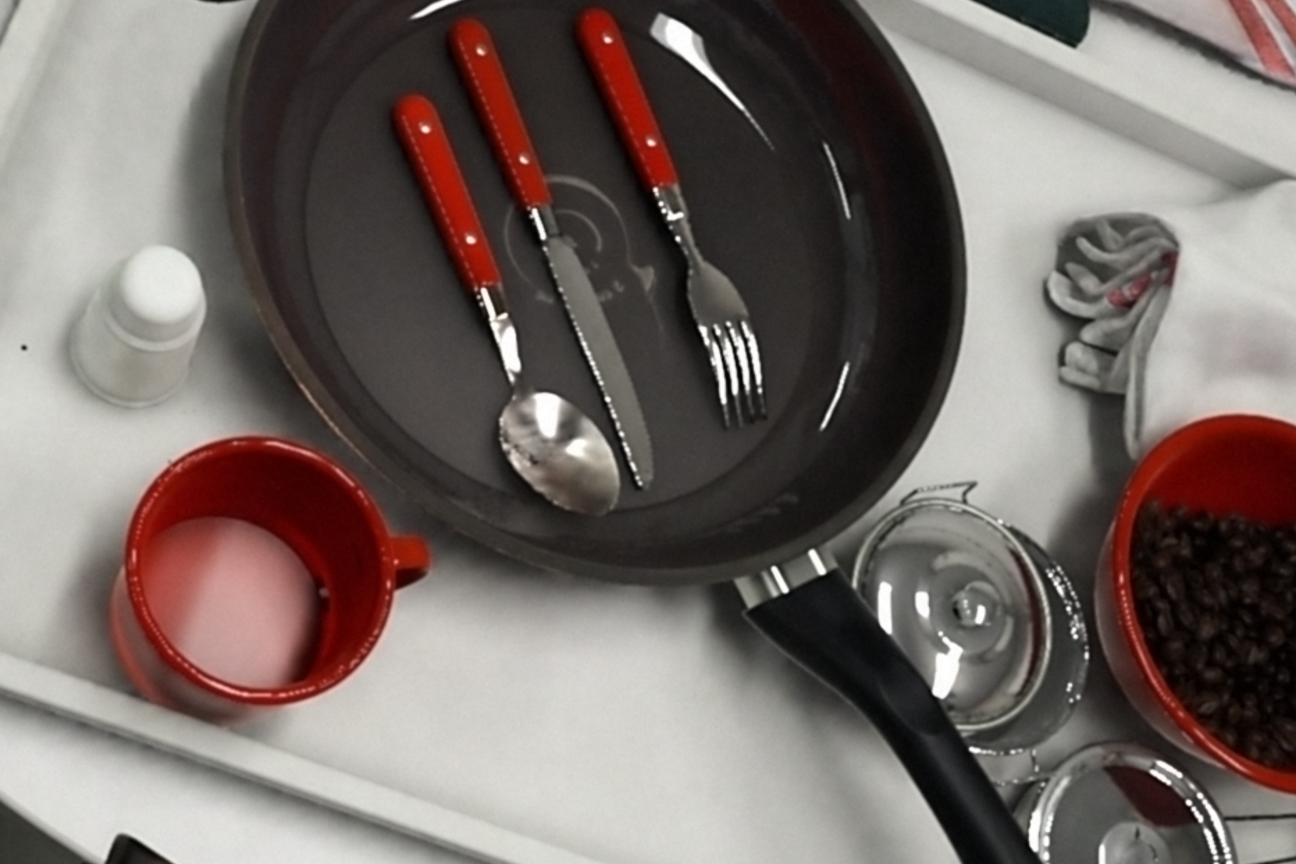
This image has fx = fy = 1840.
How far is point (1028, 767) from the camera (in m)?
0.764
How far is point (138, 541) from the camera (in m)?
0.595
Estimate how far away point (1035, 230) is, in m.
0.847
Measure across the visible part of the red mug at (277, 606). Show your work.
Actual size ≈ 9.0 cm
Edges: (137, 504), (359, 666)
Size in pixels = √((359 − 137)² + (666 − 504)²) = 275 px
